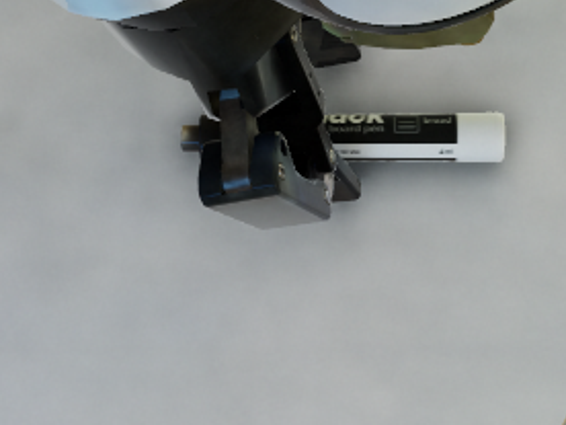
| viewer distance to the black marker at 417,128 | 67cm |
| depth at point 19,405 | 65cm |
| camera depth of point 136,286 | 67cm |
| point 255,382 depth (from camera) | 65cm |
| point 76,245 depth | 68cm |
